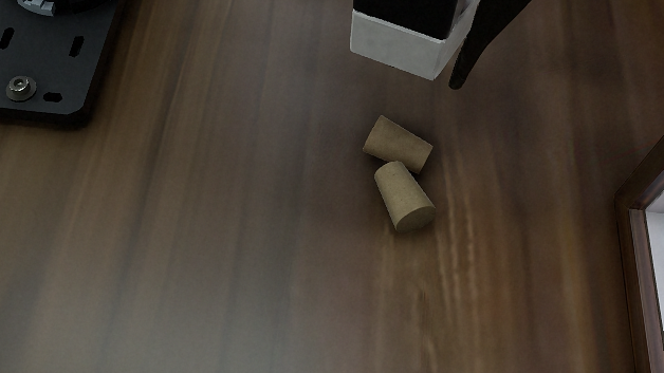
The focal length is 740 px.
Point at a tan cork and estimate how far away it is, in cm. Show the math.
Position in the image: (412, 155)
Opposite edges: (370, 132), (426, 160)
Apparent span = √((426 − 370)² + (160 − 132)²) = 63 px
True span ≈ 3.1 cm
Distance = focal length × true span / apparent span = 740 × 3.1 / 63 = 36.4 cm
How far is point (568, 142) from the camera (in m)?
0.39
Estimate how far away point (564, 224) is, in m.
0.36
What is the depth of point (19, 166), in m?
0.39
